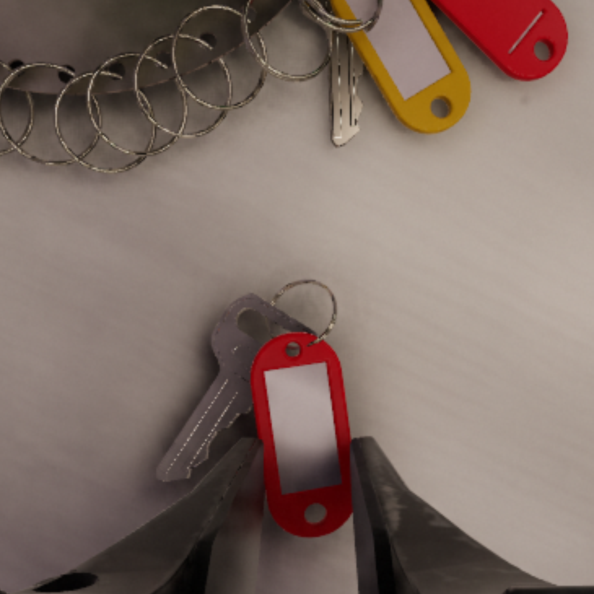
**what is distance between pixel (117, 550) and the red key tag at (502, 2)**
around 156 millimeters

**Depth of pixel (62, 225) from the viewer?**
around 159 millimeters

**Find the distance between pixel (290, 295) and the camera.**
around 161 millimeters

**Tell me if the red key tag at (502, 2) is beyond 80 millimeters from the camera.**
yes

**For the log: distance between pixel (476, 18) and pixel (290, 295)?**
around 85 millimeters

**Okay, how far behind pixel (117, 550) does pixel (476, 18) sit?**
around 79 millimeters

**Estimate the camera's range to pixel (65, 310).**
around 158 millimeters

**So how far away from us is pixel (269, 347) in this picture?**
around 143 millimeters

